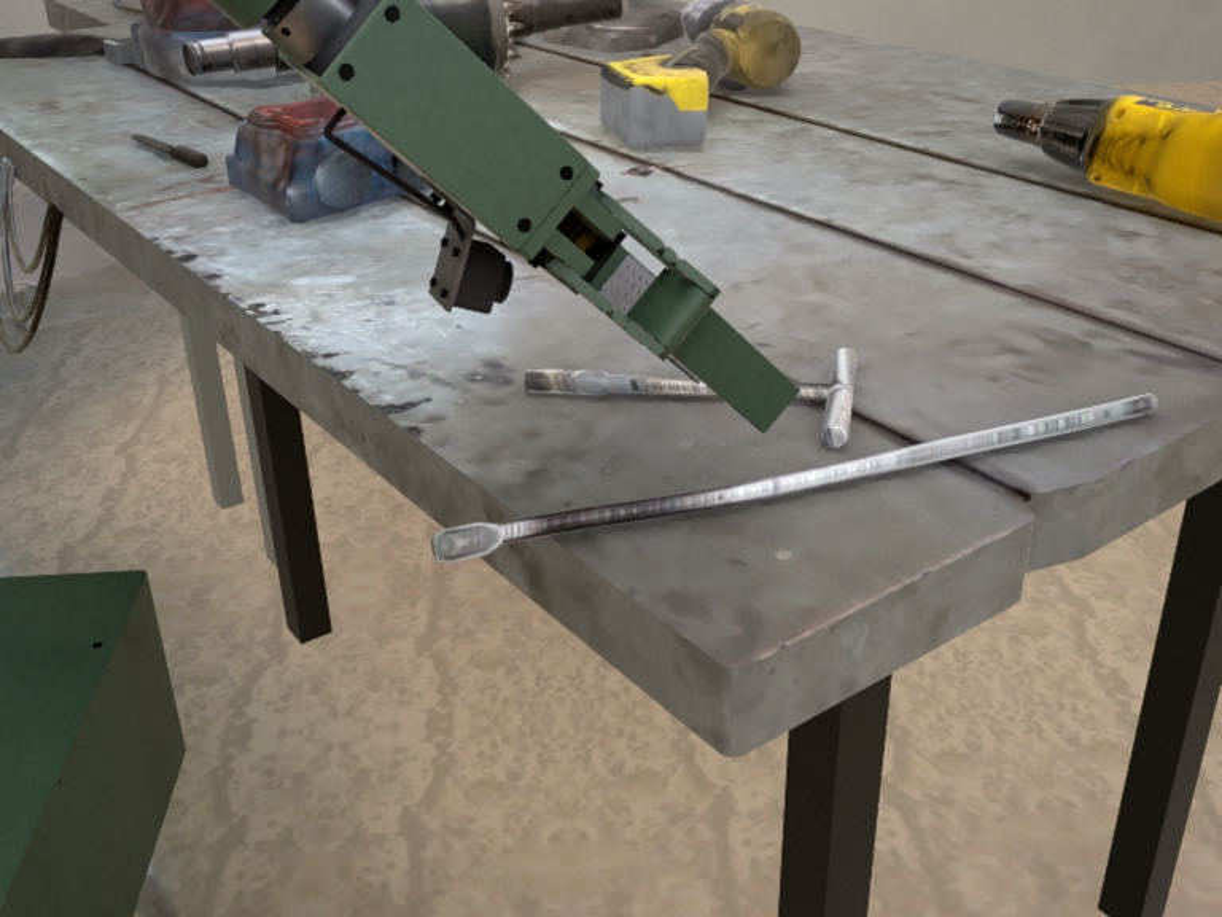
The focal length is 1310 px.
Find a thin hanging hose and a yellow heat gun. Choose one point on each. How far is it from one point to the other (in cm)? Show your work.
Thin hanging hose: pixel (45, 234), depth ≈ 110.5 cm
Yellow heat gun: pixel (1151, 152), depth ≈ 89.4 cm
Difference across the image ≈ 84.4 cm
Depth difference = 110.5 - 89.4 = 21.1 cm
Total distance = √(difference across the image² + depth difference²) = √(84.4² + 21.1²) = 87.0 cm
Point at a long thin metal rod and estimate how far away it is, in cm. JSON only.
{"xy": [527, 527], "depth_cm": 54.1}
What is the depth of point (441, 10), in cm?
119.2
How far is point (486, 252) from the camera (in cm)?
48.9
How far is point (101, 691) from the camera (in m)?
1.34
